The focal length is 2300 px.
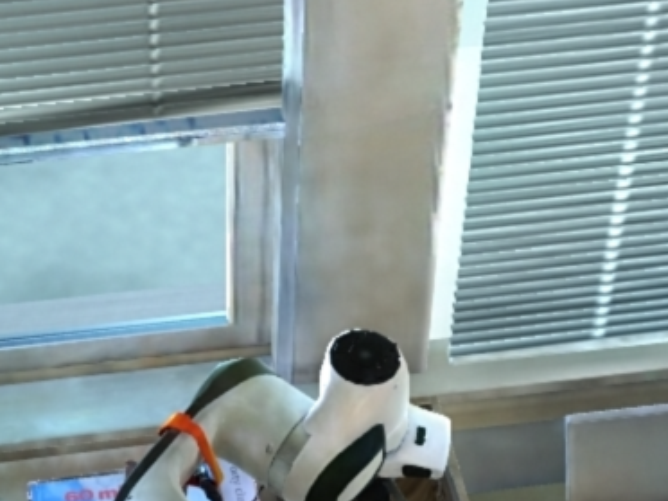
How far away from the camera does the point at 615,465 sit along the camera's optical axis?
8.038 feet

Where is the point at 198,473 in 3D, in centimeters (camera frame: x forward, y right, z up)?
(220.7, -13.0, -21.3)

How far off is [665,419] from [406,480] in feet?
1.131

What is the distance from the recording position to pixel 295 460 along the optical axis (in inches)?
85.86

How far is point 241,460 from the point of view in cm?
221.3

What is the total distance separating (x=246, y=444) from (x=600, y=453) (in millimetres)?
430

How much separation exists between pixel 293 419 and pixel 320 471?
0.191 feet

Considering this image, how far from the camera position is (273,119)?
231.1cm

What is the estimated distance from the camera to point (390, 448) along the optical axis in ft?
7.498

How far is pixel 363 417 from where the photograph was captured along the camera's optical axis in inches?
86.27

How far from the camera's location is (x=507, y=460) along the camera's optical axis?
111.45 inches

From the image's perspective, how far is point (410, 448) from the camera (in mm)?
2308

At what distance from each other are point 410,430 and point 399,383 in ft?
0.413

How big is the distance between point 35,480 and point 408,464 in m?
0.517

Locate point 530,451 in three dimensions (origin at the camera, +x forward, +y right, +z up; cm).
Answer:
(282.5, 24.1, -24.6)

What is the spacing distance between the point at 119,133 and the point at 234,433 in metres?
0.326

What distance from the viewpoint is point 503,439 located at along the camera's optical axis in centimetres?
279.7

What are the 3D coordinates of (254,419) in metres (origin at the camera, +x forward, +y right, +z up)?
(2.199, -0.076, -0.161)
